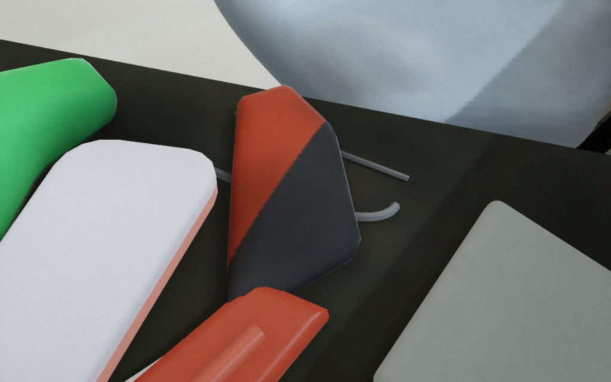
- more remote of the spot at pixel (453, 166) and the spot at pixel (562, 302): The spot at pixel (453, 166).
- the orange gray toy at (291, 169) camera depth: 0.108 m.
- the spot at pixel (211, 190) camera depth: 0.103 m.
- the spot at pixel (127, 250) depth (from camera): 0.086 m.
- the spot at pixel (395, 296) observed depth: 0.102 m.
